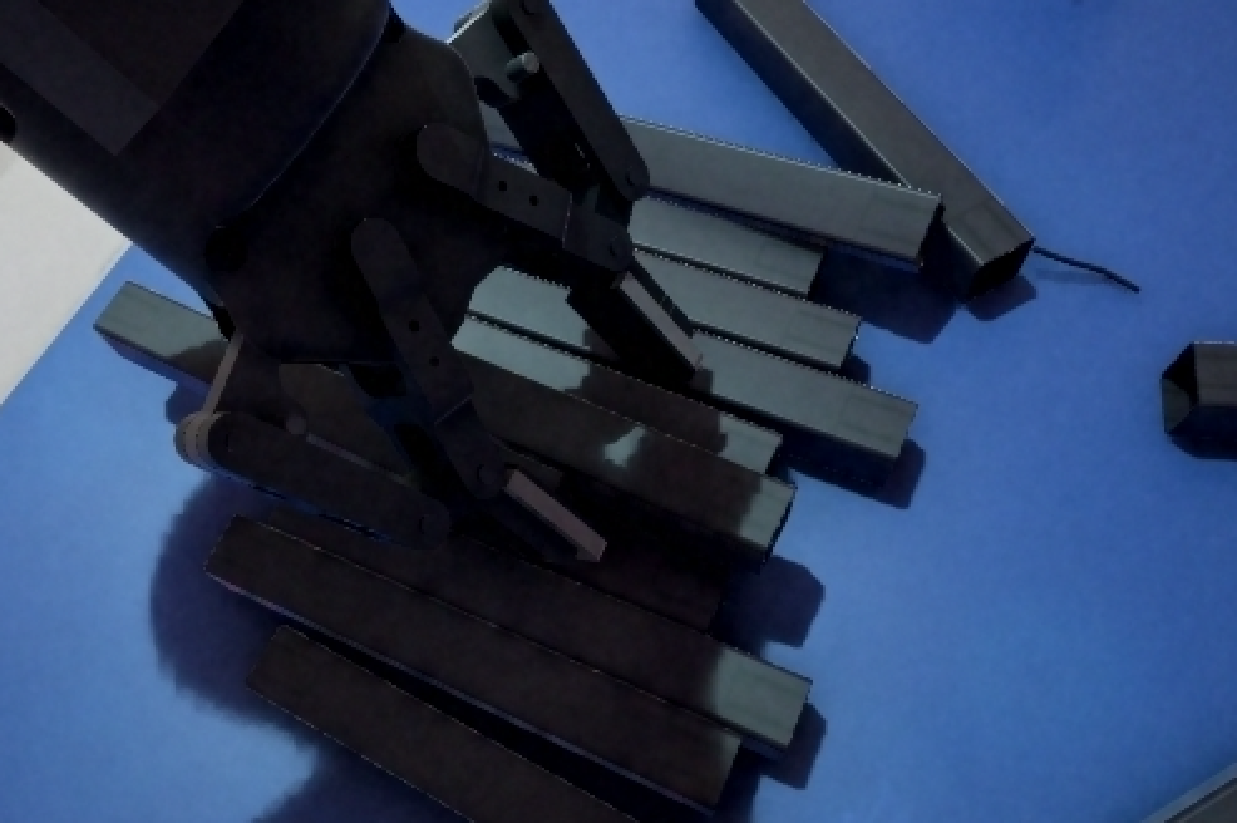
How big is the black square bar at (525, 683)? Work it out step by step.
Real size ≈ 16.7 cm
Opposite edges: (218, 541), (727, 776)
Size in the image = √((727 - 218)² + (776 - 541)²) = 561 px
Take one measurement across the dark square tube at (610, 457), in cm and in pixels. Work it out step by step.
Real size ≈ 2.7 cm
Opposite edges: (593, 501), (627, 419)
Size in the image = √((627 - 593)² + (501 - 419)²) = 89 px
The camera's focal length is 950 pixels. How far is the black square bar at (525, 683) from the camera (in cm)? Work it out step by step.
Distance from the camera = focal length × real size / size in the image = 950 × 16.7 / 561 = 28.3 cm
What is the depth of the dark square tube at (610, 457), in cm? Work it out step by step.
Distance from the camera = focal length × real size / size in the image = 950 × 2.7 / 89 = 28.8 cm
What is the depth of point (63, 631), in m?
0.320
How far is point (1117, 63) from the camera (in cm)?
33.6
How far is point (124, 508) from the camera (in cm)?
33.5
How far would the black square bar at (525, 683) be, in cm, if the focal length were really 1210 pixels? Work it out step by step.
Distance from the camera = focal length × real size / size in the image = 1210 × 16.7 / 561 = 36.0 cm
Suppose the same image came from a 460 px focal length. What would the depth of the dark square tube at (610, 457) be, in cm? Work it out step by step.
Distance from the camera = focal length × real size / size in the image = 460 × 2.7 / 89 = 14.0 cm
